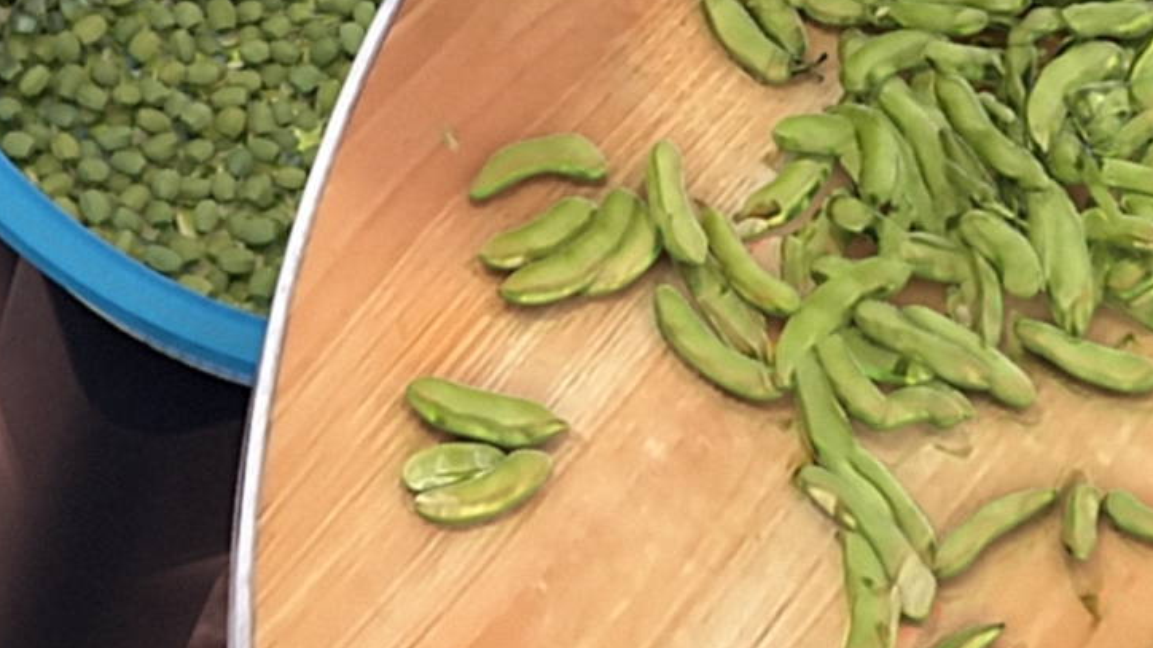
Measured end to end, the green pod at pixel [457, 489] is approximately 0.04 m.
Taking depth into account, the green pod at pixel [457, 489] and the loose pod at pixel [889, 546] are 0.14 m apart.
